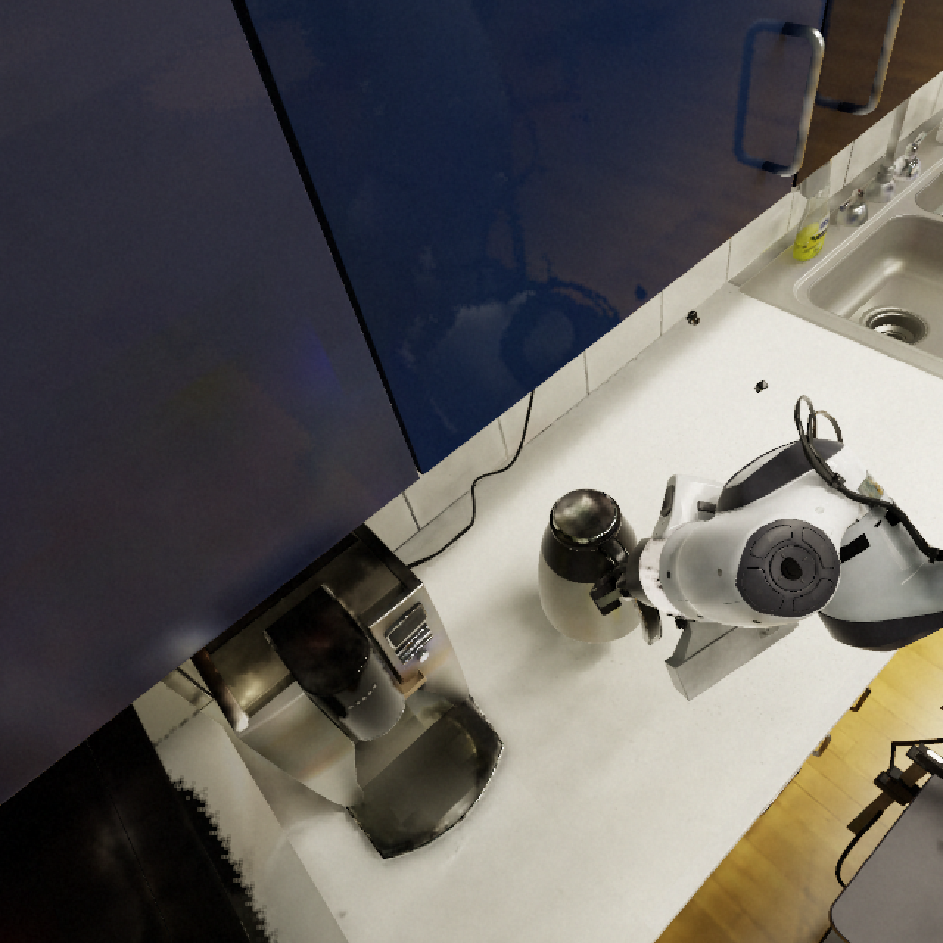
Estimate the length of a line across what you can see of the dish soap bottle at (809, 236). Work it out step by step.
True span ≈ 12.1 cm
Opposite edges: (804, 260), (819, 199)
Apparent span = sqrt((819 - 804)^2 + (260 - 199)^2) = 63 px
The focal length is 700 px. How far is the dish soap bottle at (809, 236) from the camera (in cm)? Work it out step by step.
Depth = focal length * true span / apparent span = 700 * 12.1 / 63 = 134.4 cm
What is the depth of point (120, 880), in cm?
59.4
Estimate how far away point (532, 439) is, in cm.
125.0
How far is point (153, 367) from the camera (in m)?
0.321
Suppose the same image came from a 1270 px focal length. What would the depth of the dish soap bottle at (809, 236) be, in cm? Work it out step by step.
Depth = focal length * true span / apparent span = 1270 * 12.1 / 63 = 243.9 cm
